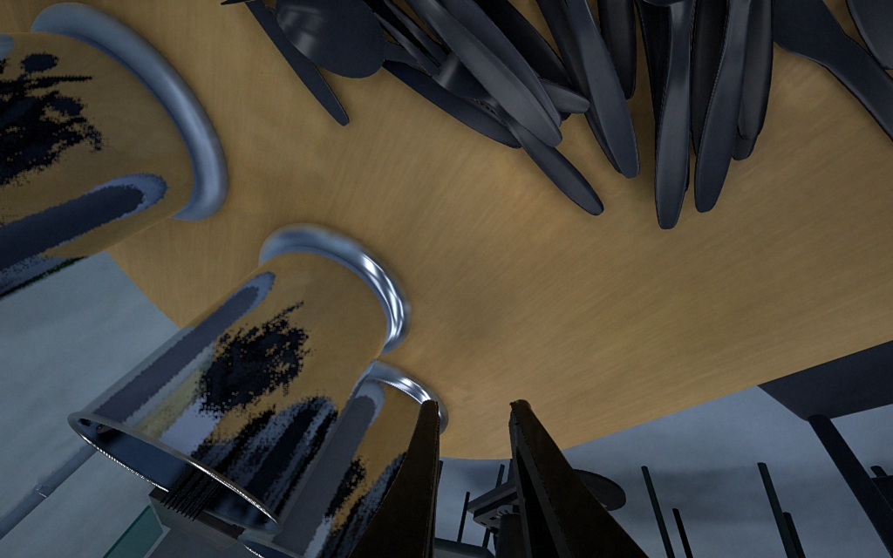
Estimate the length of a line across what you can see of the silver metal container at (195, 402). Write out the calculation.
True size ≈ 21.6 cm
Opposite edges: (163, 490), (332, 228)
Apparent size = √((332 − 163)² + (490 − 228)²) = 312 px
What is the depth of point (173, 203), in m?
0.250
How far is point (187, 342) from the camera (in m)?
0.192
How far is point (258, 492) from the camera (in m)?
0.169
